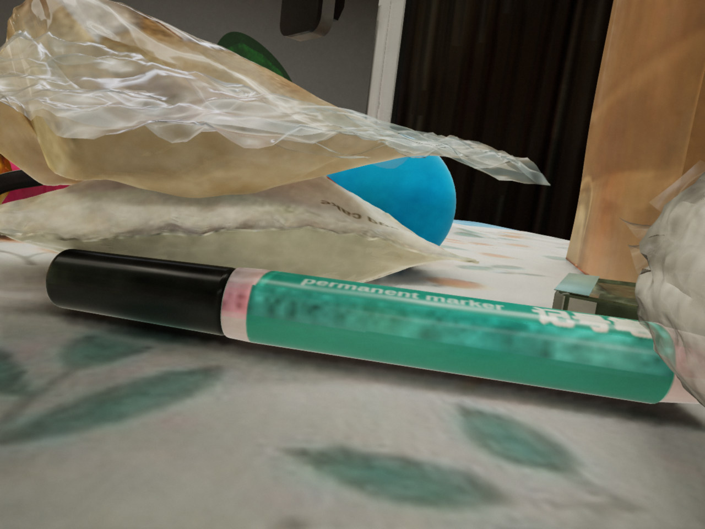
deeper object, point (615, 1) vs point (573, 442)	point (615, 1)
additional distance point (183, 155) beyond point (383, 476) (millimeters)	43
measured depth of point (437, 349) (millimeters)	107
point (324, 259) range from camera (millimeters)	134
depth of point (80, 33) (millimeters)	114
